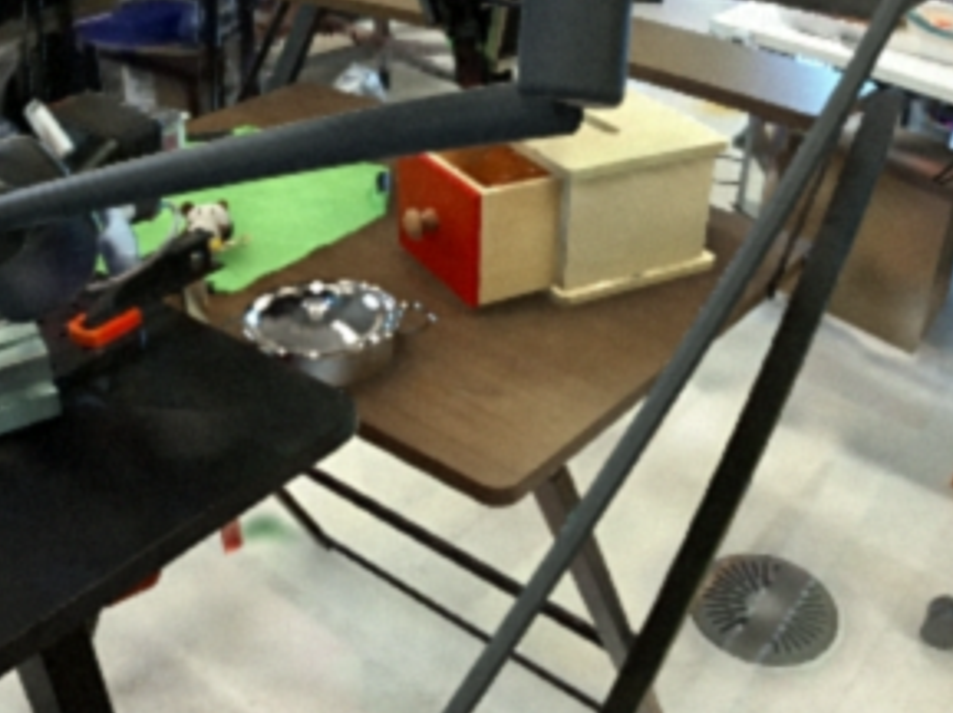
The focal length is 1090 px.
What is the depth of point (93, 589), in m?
0.476
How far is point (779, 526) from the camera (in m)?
1.648
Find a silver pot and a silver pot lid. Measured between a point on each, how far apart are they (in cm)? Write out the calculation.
Silver pot: at (370, 364), depth: about 70.1 cm
Silver pot lid: at (344, 311), depth: about 71.6 cm
Difference in the image plane: about 4.2 cm
Depth difference = 71.6 - 70.1 = 1.5 cm
Distance = sqrt(difference in the image plane^2 + depth difference^2) = sqrt(4.2^2 + 1.5^2) = 4.5 cm
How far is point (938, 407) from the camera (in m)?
1.891
